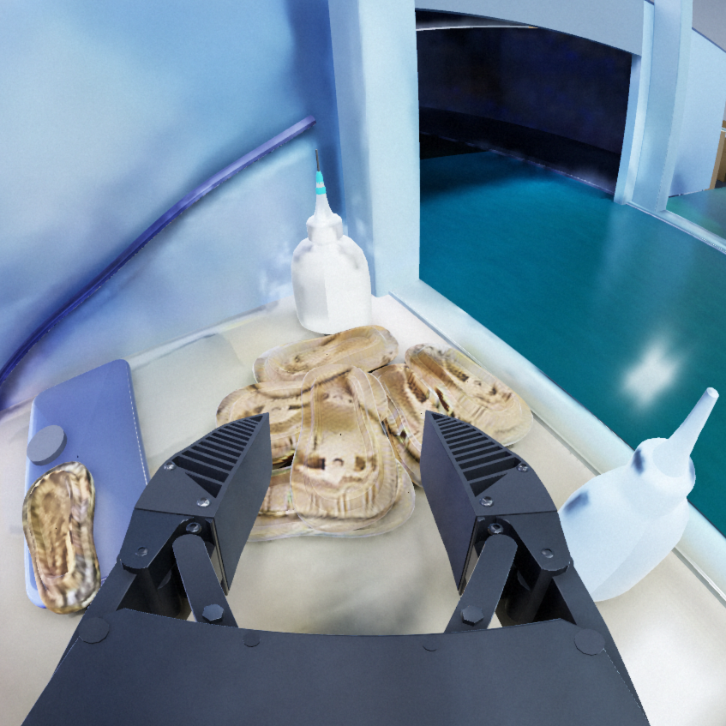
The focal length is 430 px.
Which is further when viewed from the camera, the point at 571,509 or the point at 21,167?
the point at 21,167

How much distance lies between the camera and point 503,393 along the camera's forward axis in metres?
0.211

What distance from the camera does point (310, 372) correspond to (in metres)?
0.207

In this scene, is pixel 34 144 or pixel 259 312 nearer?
pixel 34 144

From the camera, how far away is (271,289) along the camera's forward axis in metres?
0.307

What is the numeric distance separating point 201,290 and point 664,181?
1.864ft

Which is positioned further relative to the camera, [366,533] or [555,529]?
[366,533]

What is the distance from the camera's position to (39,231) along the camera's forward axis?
0.196m

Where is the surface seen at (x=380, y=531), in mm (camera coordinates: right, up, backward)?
(7, -69, -165)

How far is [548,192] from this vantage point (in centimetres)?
50.5

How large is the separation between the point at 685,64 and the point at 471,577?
618mm

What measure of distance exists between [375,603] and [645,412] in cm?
18.2

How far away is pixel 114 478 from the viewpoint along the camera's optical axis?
0.597ft

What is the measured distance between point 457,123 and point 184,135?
0.973m

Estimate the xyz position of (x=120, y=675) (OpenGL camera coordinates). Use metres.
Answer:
(-0.031, -0.040, -0.038)

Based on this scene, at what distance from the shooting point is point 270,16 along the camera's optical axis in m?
0.194

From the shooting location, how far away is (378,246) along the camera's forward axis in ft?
0.927

